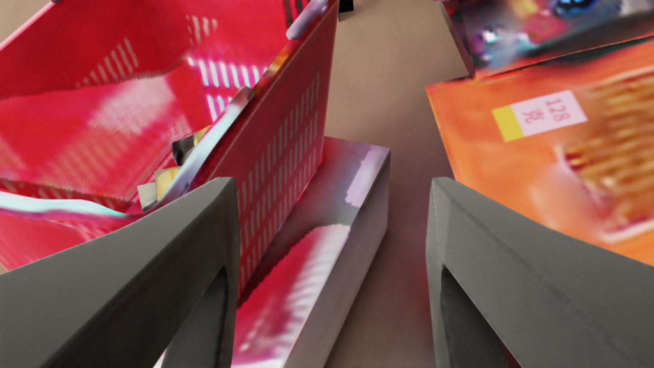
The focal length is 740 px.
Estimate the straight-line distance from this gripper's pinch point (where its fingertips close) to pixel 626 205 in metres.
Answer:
0.199

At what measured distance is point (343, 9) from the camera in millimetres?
1258

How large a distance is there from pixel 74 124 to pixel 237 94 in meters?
0.257

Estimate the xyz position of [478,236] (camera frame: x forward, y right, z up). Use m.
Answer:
(0.079, 0.016, -0.006)

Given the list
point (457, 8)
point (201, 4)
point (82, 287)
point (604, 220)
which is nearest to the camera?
point (82, 287)

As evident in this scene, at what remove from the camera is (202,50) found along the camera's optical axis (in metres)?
0.786

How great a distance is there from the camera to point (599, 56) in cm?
34.7

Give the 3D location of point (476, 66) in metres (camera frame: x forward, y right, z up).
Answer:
(0.343, 0.069, 0.055)

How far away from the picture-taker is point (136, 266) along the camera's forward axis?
6.3 centimetres

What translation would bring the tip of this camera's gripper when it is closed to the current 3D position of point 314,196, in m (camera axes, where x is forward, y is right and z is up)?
(0.641, -0.014, -0.008)

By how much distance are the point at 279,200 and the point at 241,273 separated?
8.1cm

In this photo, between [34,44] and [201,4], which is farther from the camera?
[201,4]

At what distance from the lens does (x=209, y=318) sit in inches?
3.89

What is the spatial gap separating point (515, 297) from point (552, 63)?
0.997 ft

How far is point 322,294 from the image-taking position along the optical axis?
2.236ft

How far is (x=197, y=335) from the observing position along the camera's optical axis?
0.097 meters

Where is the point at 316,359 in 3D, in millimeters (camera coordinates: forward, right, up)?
(724, -10, -172)

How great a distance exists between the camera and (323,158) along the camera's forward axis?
79.5 centimetres

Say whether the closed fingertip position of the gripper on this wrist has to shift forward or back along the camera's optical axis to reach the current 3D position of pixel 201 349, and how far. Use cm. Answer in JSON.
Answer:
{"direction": "back", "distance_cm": 1.7}

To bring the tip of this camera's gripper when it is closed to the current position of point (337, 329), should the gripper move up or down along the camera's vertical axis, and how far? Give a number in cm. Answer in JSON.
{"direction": "down", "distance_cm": 14.9}

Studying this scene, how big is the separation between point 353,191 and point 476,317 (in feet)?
2.146

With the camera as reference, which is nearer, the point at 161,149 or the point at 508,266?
the point at 508,266

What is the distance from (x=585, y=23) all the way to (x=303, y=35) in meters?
0.294

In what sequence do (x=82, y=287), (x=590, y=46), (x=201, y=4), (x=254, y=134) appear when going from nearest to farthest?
(x=82, y=287) → (x=590, y=46) → (x=254, y=134) → (x=201, y=4)

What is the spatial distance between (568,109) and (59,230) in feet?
1.146

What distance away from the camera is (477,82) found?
348 millimetres
